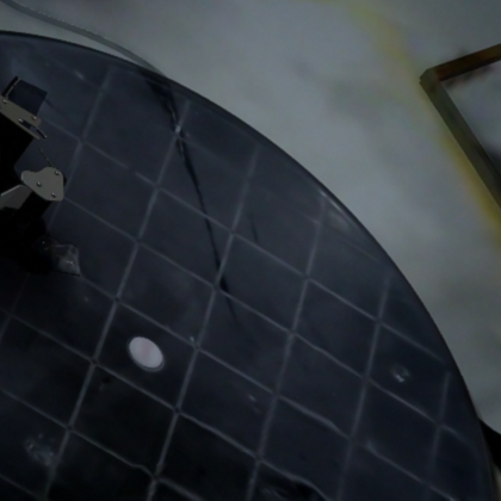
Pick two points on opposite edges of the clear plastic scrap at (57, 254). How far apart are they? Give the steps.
Actual size ≈ 5.5 cm
Opposite edges: (30, 247), (78, 261)
Size in pixels = √((78 − 30)² + (261 − 247)²) = 50 px
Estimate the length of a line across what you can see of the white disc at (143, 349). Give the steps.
Actual size ≈ 3.7 cm
Opposite edges: (133, 339), (158, 364)
Size in pixels = √((158 − 133)² + (364 − 339)²) = 35 px
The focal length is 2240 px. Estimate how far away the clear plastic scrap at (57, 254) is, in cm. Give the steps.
Distance from the camera = focal length × actual size ÷ size in pixels = 2240 × 5.5 ÷ 50 = 246.4 cm
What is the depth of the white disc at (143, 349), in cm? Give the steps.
Distance from the camera = focal length × actual size ÷ size in pixels = 2240 × 3.7 ÷ 35 = 236.8 cm
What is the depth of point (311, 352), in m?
2.497
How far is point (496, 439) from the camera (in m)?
2.608
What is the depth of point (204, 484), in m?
2.268
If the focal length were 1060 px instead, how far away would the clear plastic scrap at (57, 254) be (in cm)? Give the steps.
Distance from the camera = focal length × actual size ÷ size in pixels = 1060 × 5.5 ÷ 50 = 116.6 cm
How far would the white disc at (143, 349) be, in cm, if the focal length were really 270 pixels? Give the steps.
Distance from the camera = focal length × actual size ÷ size in pixels = 270 × 3.7 ÷ 35 = 28.5 cm
